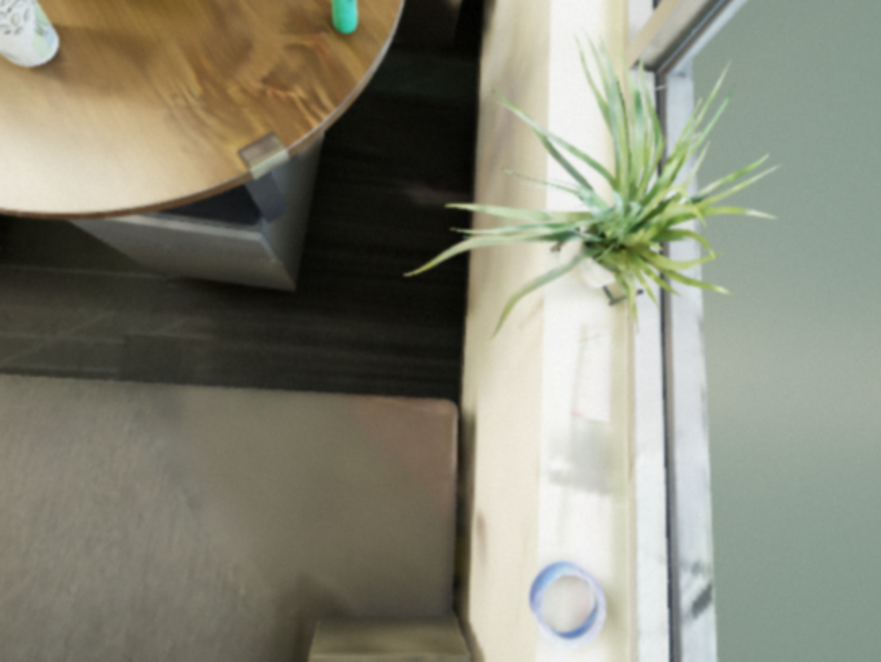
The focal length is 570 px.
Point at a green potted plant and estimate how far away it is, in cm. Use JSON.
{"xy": [609, 256], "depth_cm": 75.6}
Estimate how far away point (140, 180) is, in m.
0.624
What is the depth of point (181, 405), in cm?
119.5
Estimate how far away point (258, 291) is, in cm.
161.9
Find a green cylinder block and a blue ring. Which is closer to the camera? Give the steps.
Green cylinder block: at (346, 22), depth ≈ 67.9 cm
Blue ring: at (578, 635), depth ≈ 75.7 cm
Comparison: 67.9 < 75.7
Answer: green cylinder block
